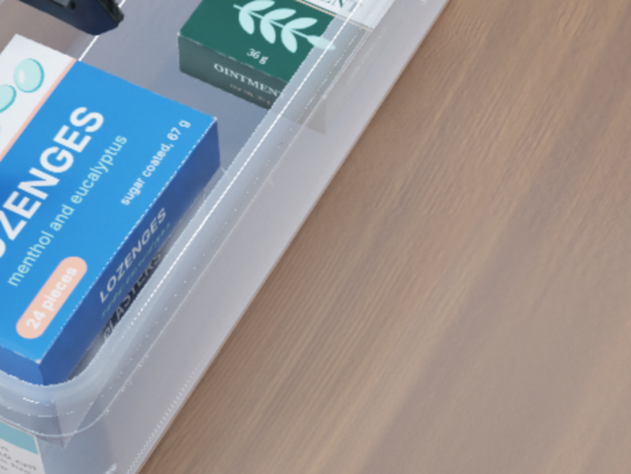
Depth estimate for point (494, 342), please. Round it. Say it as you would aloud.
eighty-eight centimetres
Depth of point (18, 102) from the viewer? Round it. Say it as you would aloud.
eighty-four centimetres
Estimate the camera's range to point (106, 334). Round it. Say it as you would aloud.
eighty-three centimetres
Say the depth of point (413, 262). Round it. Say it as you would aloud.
ninety centimetres
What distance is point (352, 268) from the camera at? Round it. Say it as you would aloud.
ninety centimetres
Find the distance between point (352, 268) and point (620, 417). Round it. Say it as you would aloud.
eleven centimetres
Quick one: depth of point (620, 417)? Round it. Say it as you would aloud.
eighty-seven centimetres
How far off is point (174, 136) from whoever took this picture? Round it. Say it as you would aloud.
eighty-three centimetres
